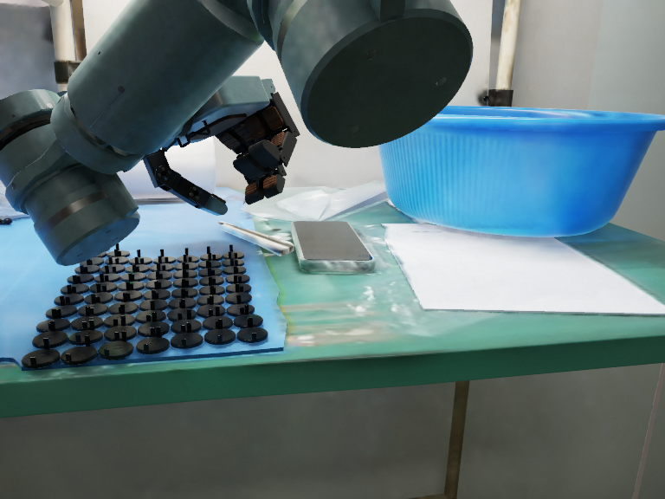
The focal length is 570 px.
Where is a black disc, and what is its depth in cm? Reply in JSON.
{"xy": [117, 320], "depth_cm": 41.2}
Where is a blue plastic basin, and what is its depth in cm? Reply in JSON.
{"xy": [591, 162], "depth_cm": 64.3}
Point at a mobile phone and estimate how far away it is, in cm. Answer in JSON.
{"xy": [312, 243], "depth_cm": 61.7}
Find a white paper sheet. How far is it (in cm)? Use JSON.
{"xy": [512, 282], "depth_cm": 54.4}
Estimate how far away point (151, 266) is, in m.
0.54
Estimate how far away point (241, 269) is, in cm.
54.1
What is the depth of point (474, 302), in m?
0.49
